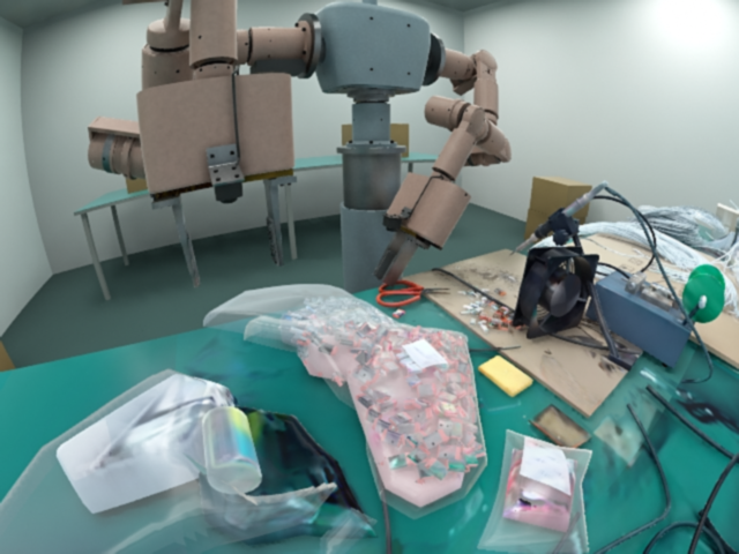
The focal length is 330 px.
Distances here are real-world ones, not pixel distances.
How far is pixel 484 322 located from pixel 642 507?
0.330 metres

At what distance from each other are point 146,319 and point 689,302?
8.093 feet

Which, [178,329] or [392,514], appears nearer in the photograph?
[392,514]

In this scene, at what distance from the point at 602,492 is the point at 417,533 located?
17.9cm

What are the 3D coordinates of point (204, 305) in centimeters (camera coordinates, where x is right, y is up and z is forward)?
(-109.7, -18.9, 198.8)

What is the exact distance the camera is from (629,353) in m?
0.347

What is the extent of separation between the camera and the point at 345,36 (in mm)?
580

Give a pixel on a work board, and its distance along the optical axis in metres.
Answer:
(567, 366), 0.358 metres

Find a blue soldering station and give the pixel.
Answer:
(621, 306)

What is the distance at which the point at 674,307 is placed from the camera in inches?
13.43

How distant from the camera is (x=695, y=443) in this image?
208mm

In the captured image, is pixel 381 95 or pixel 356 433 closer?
pixel 356 433

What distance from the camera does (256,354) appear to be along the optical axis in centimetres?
41.2

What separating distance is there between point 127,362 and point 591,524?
1.920ft

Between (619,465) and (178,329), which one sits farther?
(178,329)

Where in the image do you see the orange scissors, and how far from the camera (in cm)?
(382, 286), 57.2 cm

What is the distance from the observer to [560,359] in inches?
14.66

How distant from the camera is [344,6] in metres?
0.545

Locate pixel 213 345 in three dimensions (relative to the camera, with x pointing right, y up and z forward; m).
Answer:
(-0.225, -0.099, 0.426)

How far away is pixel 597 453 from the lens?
24.4 centimetres
